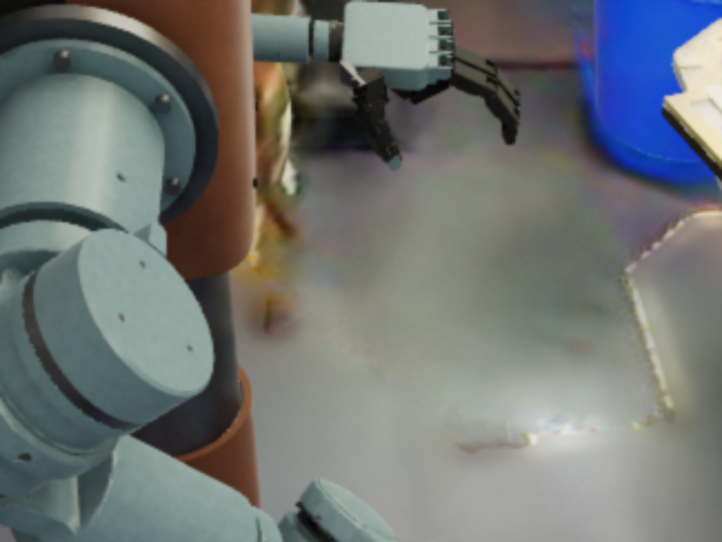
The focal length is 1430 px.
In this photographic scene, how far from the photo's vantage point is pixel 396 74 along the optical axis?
1.48m

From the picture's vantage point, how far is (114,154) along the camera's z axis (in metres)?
0.82

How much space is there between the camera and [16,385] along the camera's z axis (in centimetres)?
69.6

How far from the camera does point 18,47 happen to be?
86.0cm

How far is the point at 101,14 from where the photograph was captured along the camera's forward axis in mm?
860

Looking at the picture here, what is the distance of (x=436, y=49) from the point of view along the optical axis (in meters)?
1.49

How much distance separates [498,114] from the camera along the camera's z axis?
4.968ft

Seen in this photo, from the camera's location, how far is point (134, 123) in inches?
33.77
